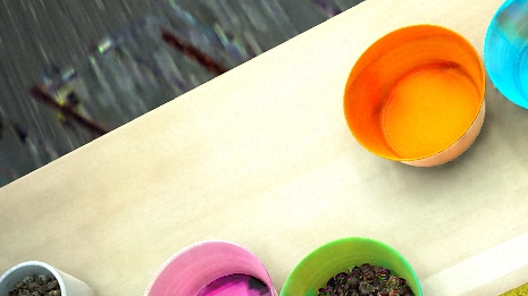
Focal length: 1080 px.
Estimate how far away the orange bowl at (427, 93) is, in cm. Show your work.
True span ≈ 11.7 cm
Edges: (411, 165), (417, 25)
Apparent span = √((417 - 411)² + (165 - 25)²) = 140 px
Depth = focal length × true span / apparent span = 1080 × 11.7 / 140 = 90.3 cm
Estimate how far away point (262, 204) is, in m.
0.924
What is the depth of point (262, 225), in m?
0.916
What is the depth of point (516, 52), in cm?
87.9
